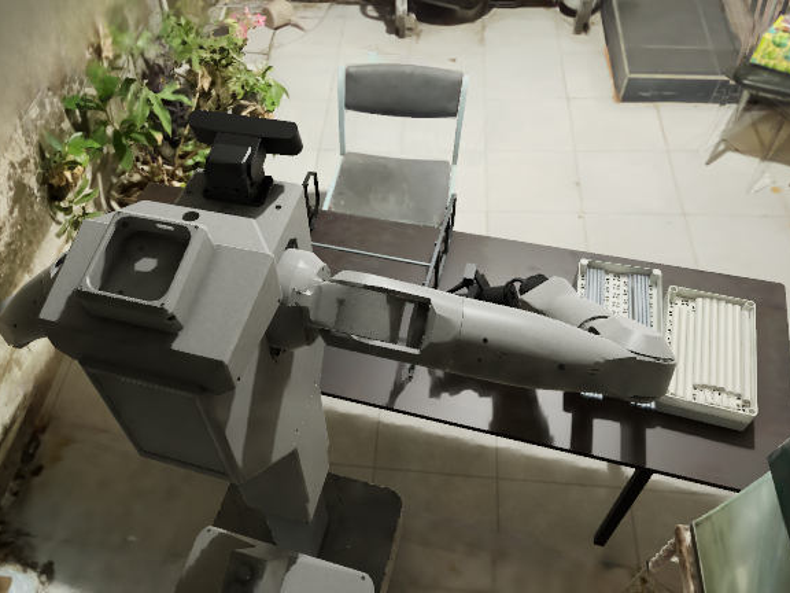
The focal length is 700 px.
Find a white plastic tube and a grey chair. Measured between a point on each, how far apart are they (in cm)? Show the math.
White plastic tube: at (715, 302), depth: about 163.1 cm
Grey chair: at (414, 87), depth: about 247.6 cm
Difference in the image plane: about 95.4 cm
Depth difference = 247.6 - 163.1 = 84.5 cm
Straight-line distance = sqrt(difference in the image plane^2 + depth difference^2) = sqrt(95.4^2 + 84.5^2) = 127.4 cm
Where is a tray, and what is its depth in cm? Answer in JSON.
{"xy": [704, 417], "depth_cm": 149.4}
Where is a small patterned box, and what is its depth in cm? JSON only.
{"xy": [782, 29], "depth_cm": 257.8}
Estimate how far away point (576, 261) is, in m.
1.814
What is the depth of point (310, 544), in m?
1.816
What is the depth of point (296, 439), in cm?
132.0
